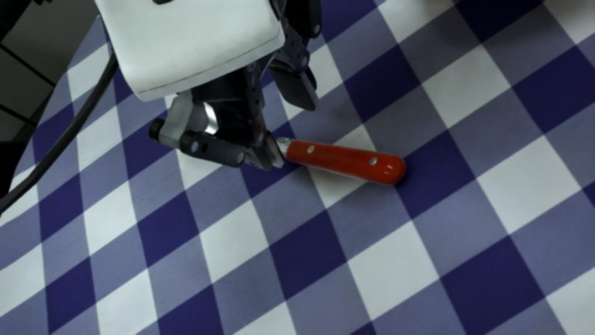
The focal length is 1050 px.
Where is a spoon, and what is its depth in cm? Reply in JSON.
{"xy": [307, 151], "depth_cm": 61.2}
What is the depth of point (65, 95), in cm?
83.4
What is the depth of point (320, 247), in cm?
57.8
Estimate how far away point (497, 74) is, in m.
0.578
